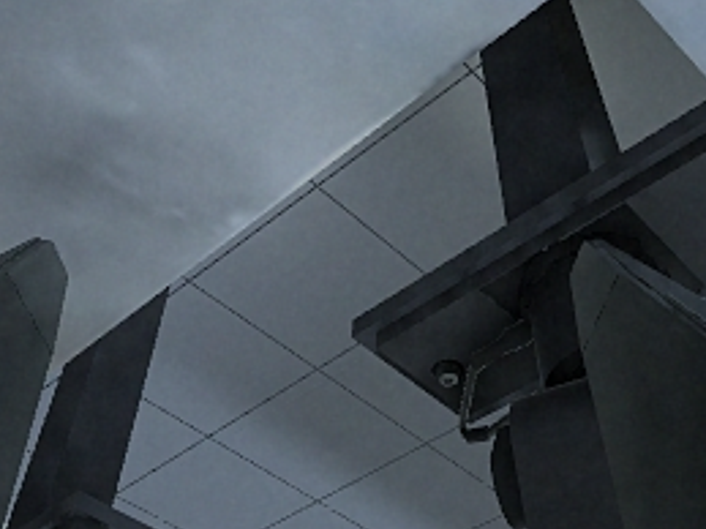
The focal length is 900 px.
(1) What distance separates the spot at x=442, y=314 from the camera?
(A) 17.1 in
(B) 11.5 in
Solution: A
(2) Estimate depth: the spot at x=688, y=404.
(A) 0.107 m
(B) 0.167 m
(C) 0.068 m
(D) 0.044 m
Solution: A
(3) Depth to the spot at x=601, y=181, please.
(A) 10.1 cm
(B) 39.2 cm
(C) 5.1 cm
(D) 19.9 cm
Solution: B
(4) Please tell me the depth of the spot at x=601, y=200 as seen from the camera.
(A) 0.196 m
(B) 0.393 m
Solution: B
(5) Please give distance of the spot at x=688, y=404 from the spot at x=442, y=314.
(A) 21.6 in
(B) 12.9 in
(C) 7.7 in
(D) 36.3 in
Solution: B
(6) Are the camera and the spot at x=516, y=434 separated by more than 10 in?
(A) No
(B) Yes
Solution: B
